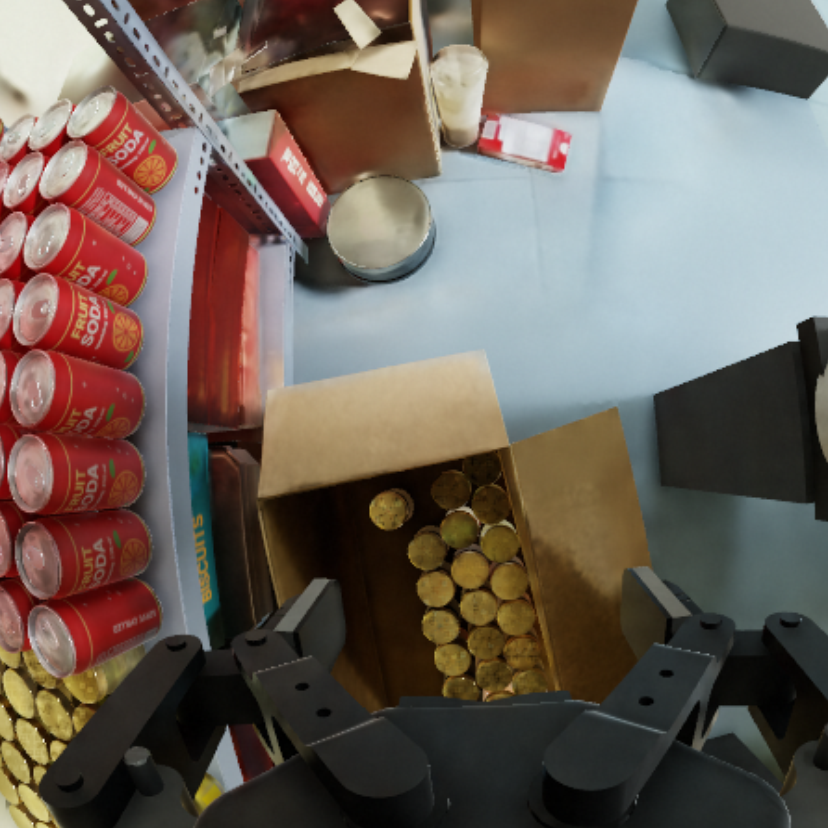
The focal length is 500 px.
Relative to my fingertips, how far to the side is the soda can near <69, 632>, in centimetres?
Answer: 27.3 centimetres left
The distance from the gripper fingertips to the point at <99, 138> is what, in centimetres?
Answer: 43.4 centimetres
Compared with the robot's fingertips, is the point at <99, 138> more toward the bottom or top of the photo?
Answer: top
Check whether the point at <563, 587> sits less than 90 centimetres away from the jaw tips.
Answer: yes
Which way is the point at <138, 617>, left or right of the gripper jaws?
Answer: left
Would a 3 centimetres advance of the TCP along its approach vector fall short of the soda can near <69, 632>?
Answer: yes
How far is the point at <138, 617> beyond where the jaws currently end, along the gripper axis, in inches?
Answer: 6.0 inches
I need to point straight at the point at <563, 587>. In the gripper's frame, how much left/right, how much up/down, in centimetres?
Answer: 8.5 centimetres right, 13.7 centimetres down
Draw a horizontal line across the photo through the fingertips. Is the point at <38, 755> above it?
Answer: no
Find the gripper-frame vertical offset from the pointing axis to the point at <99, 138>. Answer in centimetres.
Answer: 27.1 centimetres up
